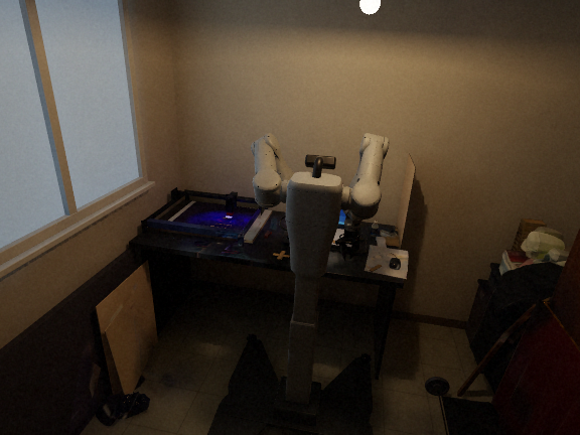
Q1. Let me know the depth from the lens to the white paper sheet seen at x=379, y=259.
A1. Approximately 1.95m.

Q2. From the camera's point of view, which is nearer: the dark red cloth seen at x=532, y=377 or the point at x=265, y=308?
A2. The dark red cloth seen at x=532, y=377 is the nearer one.

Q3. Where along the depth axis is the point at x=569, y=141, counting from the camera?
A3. Somewhere near 2.01m.

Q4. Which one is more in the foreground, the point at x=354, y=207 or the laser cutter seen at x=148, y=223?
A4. That's the point at x=354, y=207.

